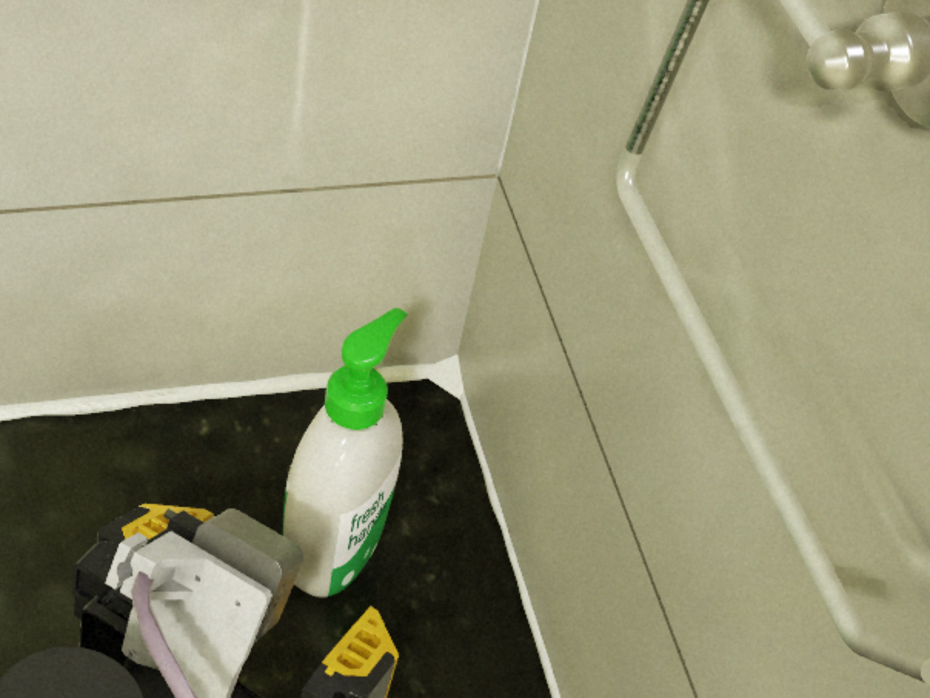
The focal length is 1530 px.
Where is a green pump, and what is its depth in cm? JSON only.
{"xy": [364, 402], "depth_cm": 71.5}
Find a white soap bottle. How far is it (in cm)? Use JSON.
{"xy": [333, 513], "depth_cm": 74.1}
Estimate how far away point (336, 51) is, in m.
0.729
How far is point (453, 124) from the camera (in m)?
0.779
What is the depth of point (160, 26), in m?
0.698
